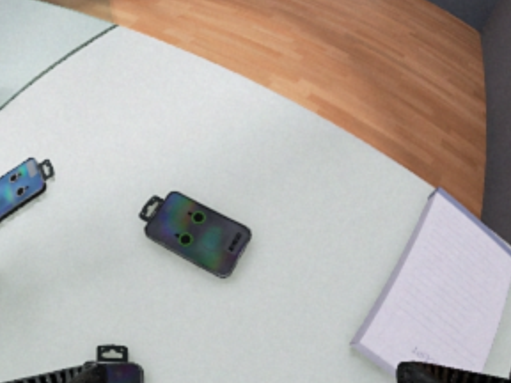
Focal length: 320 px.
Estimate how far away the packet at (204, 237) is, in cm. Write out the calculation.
Actual span ≈ 10.7 cm
Edges: (143, 206), (241, 256)
Span in the image = sqrt((241 - 143)^2 + (256 - 206)^2) = 110 px
Distance from the camera = focal length * actual span / span in the image = 320 * 10.7 / 110 = 31.1 cm
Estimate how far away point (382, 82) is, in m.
1.674
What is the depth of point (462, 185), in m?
1.364
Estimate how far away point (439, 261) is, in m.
0.280
